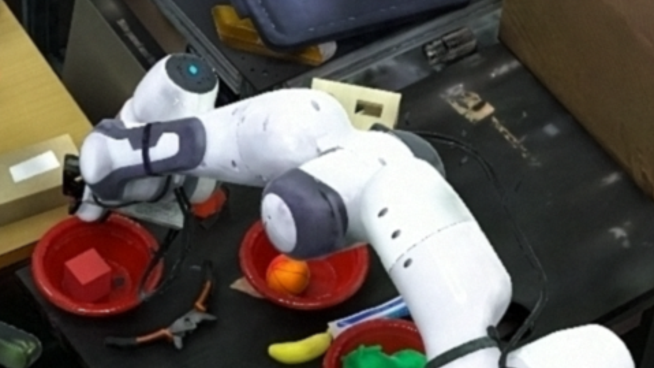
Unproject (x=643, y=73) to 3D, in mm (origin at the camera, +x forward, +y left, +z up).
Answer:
(3468, -443, 155)

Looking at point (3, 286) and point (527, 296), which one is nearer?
point (527, 296)

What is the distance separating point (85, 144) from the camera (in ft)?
9.992

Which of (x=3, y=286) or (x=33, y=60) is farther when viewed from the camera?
(x=3, y=286)

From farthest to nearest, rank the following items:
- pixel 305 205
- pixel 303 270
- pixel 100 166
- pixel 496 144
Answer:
pixel 496 144
pixel 303 270
pixel 100 166
pixel 305 205

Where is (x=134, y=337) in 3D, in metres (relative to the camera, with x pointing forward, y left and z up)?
(3.353, 0.259, -0.206)

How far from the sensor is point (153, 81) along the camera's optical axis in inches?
121.58

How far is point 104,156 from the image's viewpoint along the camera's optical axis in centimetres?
301.1

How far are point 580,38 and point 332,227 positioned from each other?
3.250 feet

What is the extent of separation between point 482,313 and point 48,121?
1.153 meters

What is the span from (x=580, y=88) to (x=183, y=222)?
0.814 meters

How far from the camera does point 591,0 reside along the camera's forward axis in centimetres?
350.9

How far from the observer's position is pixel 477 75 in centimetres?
372.8

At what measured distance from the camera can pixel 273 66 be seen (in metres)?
3.599

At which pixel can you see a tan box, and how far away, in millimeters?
(22, 185), 3429 millimeters

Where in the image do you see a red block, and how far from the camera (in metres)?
(81,279), 3.348 metres

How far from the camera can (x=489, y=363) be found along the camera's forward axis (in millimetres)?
2560

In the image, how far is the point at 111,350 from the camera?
3335 mm

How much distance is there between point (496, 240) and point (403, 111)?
273mm
